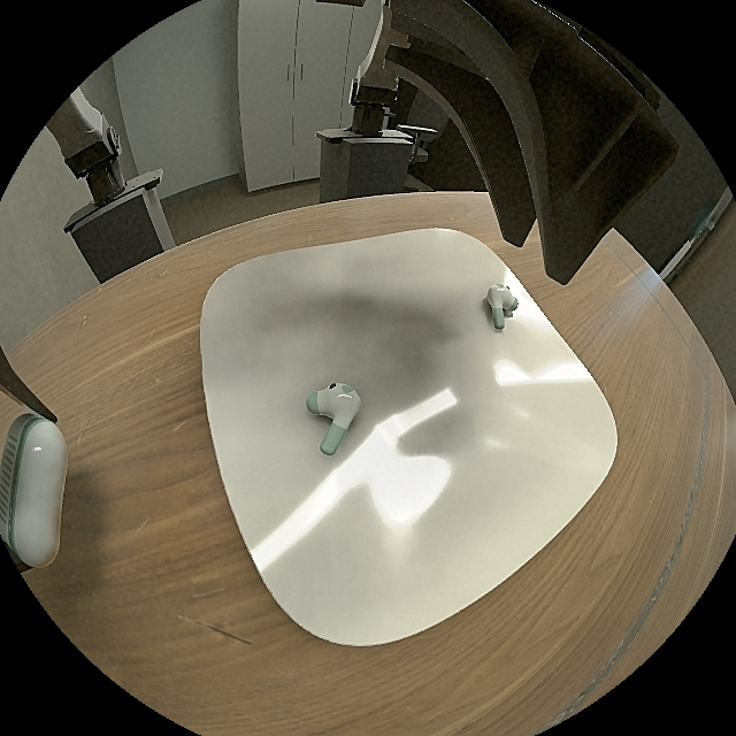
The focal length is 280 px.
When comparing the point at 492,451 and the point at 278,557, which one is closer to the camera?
the point at 278,557

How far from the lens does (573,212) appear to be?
0.226ft

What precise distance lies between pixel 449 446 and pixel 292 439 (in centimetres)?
7.3

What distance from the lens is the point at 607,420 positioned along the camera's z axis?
12.5cm

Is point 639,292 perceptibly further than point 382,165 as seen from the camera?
No

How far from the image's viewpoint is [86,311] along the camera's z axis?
14.7cm

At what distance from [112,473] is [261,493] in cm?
9.9

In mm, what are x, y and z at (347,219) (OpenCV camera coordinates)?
(-18, -135, 227)

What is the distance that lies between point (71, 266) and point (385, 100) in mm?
1228

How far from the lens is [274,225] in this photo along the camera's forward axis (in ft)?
0.697

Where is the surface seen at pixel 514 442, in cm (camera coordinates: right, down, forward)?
(7.7, 3.9, 12.8)

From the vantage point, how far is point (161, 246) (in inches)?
13.85

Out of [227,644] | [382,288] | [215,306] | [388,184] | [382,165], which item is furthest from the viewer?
[388,184]

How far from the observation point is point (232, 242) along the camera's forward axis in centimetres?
19.7

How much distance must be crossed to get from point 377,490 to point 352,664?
0.293 feet

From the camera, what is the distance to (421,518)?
10.5 centimetres

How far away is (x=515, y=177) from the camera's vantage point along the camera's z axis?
0.102 meters
